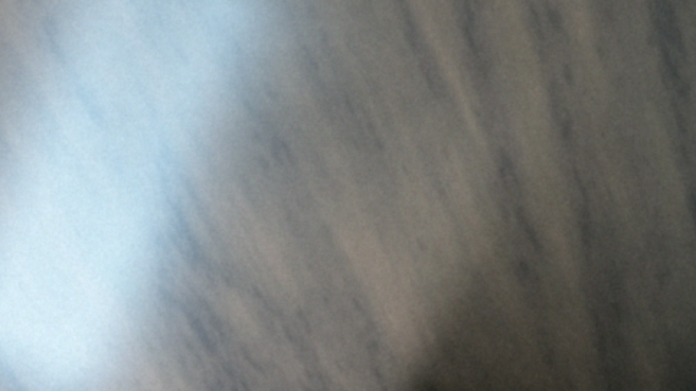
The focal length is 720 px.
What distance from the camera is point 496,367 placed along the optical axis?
0.297ft

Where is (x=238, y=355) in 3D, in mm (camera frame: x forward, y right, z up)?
(96, -14, -21)

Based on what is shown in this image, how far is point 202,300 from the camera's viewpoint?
9.6 cm

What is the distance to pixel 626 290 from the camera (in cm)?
8.6

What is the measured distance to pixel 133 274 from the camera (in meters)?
0.097

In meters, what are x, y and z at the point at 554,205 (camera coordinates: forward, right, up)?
(0.086, 0.025, -0.001)

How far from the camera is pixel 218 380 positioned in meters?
0.097

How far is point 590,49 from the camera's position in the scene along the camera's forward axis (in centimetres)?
8.2

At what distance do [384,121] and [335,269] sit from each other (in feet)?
0.064

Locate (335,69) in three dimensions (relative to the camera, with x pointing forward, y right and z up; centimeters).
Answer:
(8.7, -0.1, 1.5)

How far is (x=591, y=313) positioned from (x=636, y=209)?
0.047 ft

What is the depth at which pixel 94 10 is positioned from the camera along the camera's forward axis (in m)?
0.091

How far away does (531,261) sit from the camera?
87 millimetres

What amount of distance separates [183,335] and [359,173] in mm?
32

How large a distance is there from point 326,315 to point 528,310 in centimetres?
2.6

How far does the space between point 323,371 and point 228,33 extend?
0.142 ft

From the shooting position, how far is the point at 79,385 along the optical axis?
101 mm

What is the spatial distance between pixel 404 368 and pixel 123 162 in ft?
0.142
